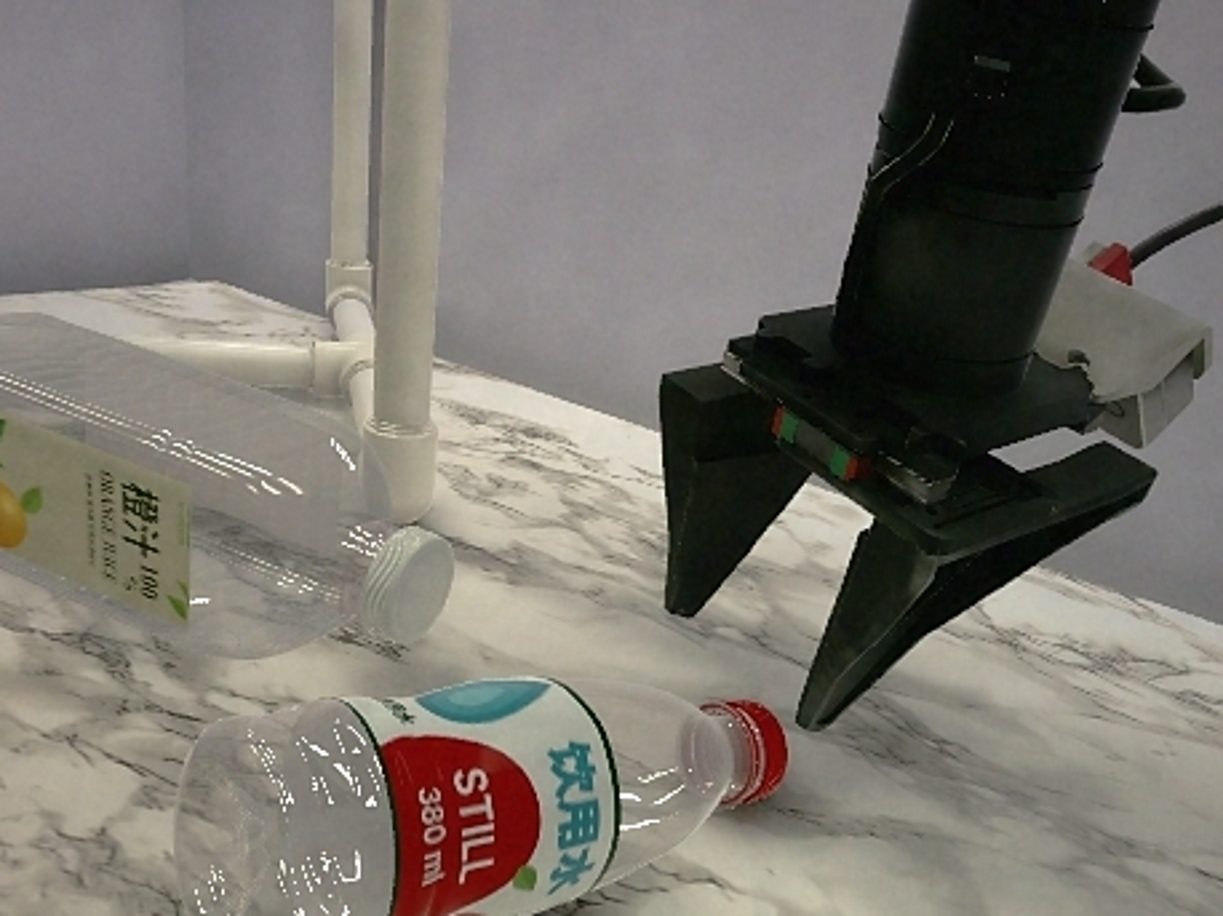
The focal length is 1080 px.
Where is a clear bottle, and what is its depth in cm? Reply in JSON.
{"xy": [343, 805], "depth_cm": 22.2}
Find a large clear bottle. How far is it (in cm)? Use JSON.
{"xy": [62, 476], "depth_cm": 36.4}
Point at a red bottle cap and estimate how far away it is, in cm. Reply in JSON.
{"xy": [773, 759], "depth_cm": 33.2}
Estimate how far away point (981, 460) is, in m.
0.30
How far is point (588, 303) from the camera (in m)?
0.73
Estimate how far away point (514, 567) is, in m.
0.48
